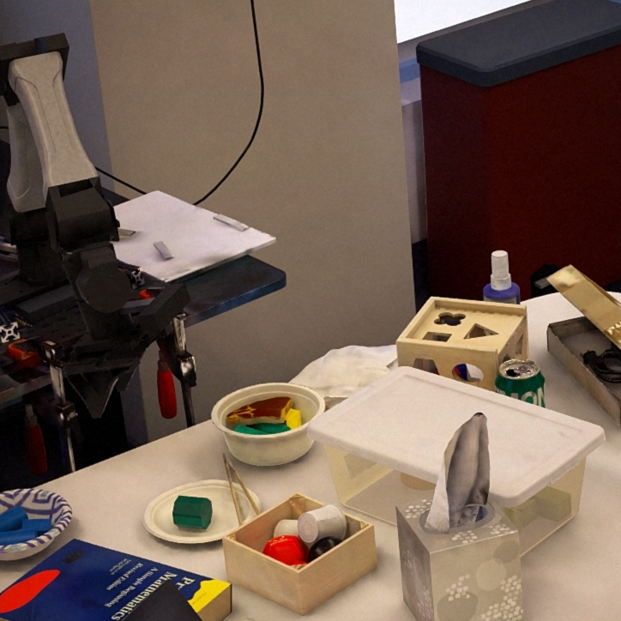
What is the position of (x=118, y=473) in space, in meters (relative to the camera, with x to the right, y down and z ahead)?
(-0.259, 0.220, 2.768)

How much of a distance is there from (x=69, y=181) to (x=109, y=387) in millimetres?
263

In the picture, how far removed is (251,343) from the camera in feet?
13.904

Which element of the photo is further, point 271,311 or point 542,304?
point 271,311

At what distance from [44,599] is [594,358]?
34.61 inches

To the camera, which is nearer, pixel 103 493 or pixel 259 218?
pixel 103 493

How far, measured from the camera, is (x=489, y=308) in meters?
2.808

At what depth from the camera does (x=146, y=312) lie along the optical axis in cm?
251.3

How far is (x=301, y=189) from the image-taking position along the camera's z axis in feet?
13.752

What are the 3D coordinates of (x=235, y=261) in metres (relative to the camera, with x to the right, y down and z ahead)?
(-0.110, -0.072, 3.007)

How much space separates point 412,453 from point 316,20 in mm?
1751

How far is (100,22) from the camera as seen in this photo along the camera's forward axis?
379.1 centimetres

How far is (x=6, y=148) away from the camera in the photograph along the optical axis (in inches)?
138.74

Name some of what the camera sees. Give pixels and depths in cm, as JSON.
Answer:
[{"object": "white cylinder", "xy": [314, 527], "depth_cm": 247.7}, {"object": "brown toy steak", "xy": [256, 412], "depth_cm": 278.8}, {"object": "tissue box", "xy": [460, 570], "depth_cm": 229.8}, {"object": "wooden box", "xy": [341, 571], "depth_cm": 245.2}]

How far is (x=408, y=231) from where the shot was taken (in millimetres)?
4401

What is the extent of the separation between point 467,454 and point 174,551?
1.512 feet

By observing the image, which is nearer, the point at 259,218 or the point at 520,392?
the point at 520,392

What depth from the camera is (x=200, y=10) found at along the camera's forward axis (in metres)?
3.913
